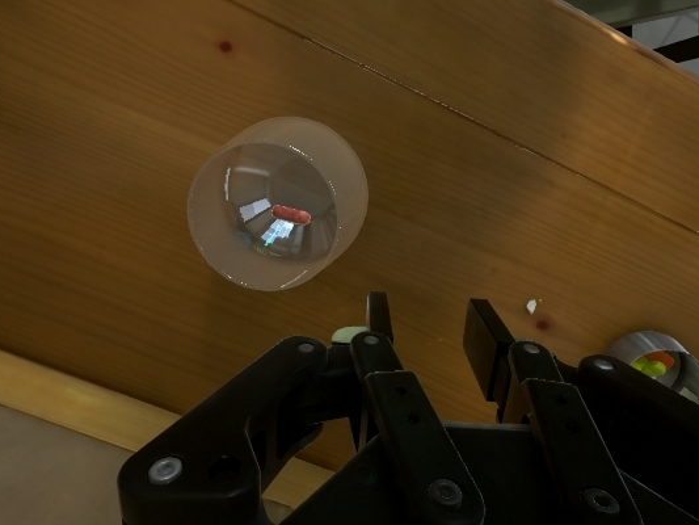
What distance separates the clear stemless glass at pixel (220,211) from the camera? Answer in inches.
The depth is 10.1 inches.
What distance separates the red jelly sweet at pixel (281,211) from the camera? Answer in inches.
The depth is 11.0 inches.
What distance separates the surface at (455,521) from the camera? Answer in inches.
The depth is 2.4 inches.
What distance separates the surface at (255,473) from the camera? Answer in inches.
The depth is 2.9 inches.
